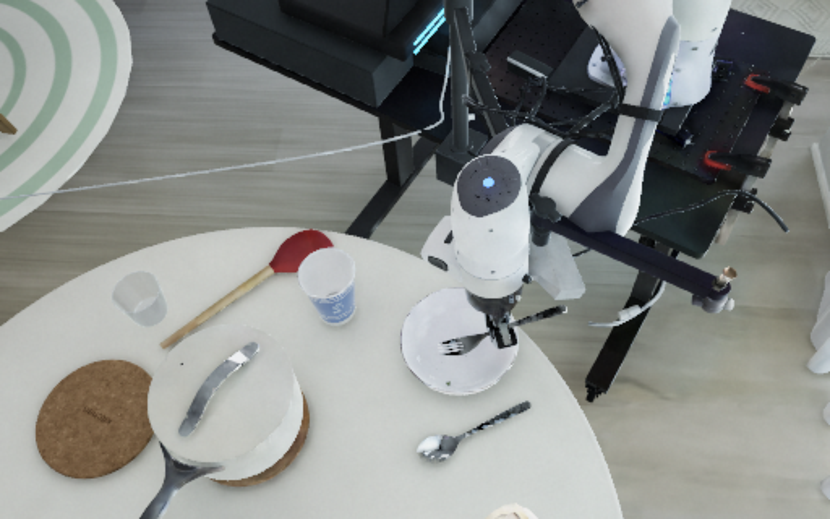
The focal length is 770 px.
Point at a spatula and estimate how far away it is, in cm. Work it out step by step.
Pixel: (307, 245)
Opposite edges: (160, 345), (323, 233)
Size in pixels = √((323 − 160)² + (345 − 233)²) = 198 px
Real size ≈ 32.4 cm
Depth = focal length × real size ÷ size in pixels = 770 × 32.4 ÷ 198 = 126.0 cm
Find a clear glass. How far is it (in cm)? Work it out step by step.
Pixel: (146, 289)
Opposite edges: (121, 278), (162, 319)
Size in pixels = √((162 − 121)² + (319 − 278)²) = 58 px
Real size ≈ 9.2 cm
Depth = focal length × real size ÷ size in pixels = 770 × 9.2 ÷ 58 = 122.1 cm
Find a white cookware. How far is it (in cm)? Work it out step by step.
Pixel: (245, 398)
Opposite edges: (149, 393), (293, 393)
Size in pixels = 293 − 149 = 144 px
Real size ≈ 20.1 cm
Depth = focal length × real size ÷ size in pixels = 770 × 20.1 ÷ 144 = 107.5 cm
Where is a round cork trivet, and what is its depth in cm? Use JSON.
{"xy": [109, 396], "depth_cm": 118.7}
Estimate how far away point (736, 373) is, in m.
1.971
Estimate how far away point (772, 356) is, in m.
1.992
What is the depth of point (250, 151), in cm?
246.7
